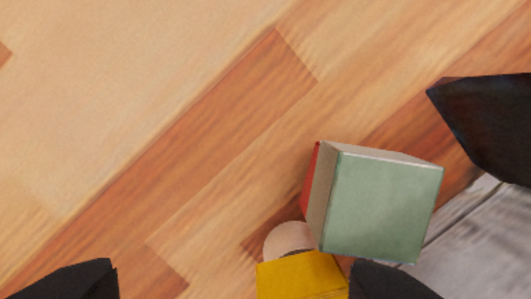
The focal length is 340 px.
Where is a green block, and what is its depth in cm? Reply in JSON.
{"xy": [342, 221], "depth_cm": 9.3}
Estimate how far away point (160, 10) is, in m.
0.131
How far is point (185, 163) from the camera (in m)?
0.147
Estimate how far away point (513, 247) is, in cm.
11.2
